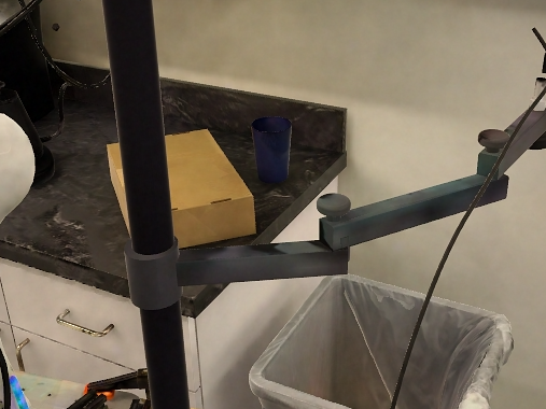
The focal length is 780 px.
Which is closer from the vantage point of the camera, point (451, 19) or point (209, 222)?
point (209, 222)

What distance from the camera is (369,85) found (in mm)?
1626

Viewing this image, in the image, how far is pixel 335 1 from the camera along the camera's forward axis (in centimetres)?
158.0

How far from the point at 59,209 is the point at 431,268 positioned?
0.816 meters

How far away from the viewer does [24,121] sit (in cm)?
160.7

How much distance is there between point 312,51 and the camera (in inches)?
65.10

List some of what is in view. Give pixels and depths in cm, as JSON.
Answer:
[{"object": "dark blue cup", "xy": [278, 145], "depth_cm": 154.5}, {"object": "kettle lid", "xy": [9, 96], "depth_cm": 158.3}]

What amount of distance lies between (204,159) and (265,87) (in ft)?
1.041

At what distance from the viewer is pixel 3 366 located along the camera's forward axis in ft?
2.784

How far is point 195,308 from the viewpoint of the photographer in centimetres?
126.0

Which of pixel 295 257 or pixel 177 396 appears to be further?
pixel 177 396

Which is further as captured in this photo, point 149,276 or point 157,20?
point 157,20

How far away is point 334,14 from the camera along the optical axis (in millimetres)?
1593

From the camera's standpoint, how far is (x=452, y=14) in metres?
1.478

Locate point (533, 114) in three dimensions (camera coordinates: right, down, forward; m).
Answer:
(0.258, -0.089, 0.775)

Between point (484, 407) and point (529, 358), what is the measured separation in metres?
0.557

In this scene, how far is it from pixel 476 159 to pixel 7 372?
1054 millimetres

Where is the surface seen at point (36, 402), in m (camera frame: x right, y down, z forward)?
(-0.308, 0.257, 1.016)
